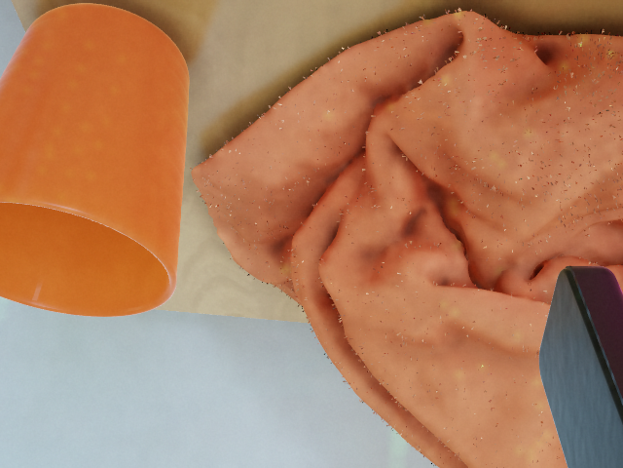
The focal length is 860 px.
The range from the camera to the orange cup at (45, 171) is 9.3 inches.
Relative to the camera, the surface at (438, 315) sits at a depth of 11.6 inches.
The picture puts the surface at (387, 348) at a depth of 12.4 inches.
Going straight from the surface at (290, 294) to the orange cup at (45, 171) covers 8.2 inches.
